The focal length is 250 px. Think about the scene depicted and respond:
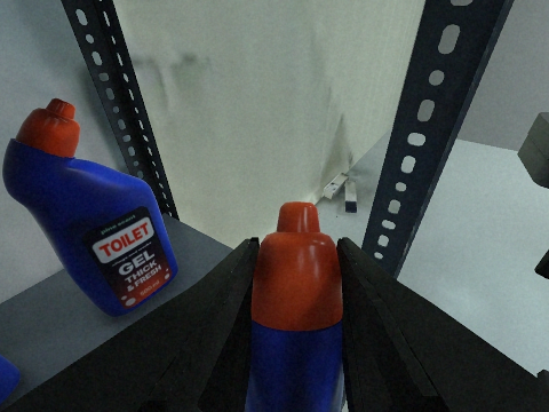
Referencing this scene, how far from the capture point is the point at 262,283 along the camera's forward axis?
0.079 metres

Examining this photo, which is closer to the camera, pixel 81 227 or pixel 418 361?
pixel 418 361

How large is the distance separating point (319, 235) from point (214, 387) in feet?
0.178

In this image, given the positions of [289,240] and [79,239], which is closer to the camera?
[289,240]

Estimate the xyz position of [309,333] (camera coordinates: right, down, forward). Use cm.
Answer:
(1.1, 3.7, 7.0)

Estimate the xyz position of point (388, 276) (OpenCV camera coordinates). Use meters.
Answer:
(0.030, 0.019, 0.062)

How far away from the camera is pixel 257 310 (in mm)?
79

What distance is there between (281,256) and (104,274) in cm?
25.1

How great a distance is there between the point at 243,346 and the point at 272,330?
0.046 feet

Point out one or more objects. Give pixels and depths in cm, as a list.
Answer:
- blue bottle (98, 211): 23.4 cm
- white elongated box (331, 192): 201.4 cm

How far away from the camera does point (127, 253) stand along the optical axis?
26.9 centimetres

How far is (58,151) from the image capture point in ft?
0.672

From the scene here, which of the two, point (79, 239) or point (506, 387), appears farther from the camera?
point (79, 239)

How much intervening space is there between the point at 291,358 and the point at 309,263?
0.087 ft

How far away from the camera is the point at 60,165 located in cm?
20.9

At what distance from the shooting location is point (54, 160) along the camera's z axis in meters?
0.205

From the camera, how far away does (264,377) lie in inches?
2.89

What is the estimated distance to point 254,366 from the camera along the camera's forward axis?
7.8 centimetres
